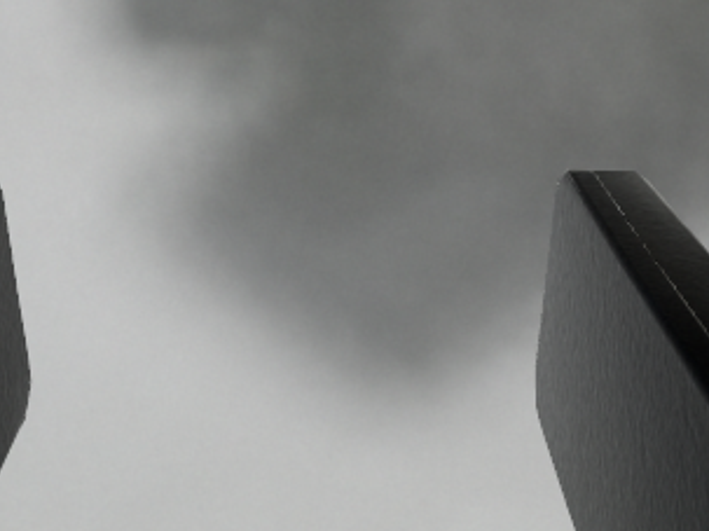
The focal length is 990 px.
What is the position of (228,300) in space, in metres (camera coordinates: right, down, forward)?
(-0.028, 0.007, 0.215)

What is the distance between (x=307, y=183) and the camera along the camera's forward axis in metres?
0.203

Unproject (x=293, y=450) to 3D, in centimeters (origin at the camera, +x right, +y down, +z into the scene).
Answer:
(-1.5, 4.3, 23.7)

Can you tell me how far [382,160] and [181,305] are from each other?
54 mm

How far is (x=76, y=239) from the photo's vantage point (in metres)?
0.205

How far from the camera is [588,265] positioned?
0.217 feet

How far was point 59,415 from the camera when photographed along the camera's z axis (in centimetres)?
22.7

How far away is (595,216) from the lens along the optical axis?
0.065m

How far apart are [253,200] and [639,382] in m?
0.154

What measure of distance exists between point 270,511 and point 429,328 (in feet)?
0.208

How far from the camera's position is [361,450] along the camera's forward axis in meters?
0.239

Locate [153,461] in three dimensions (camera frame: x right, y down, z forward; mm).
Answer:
(-48, 46, 236)

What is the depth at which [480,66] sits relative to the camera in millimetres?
193

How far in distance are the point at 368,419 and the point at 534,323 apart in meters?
0.045

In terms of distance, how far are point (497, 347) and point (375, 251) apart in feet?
0.124

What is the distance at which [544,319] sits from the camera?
0.262ft

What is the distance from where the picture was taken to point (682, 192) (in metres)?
0.211

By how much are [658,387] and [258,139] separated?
0.152 meters
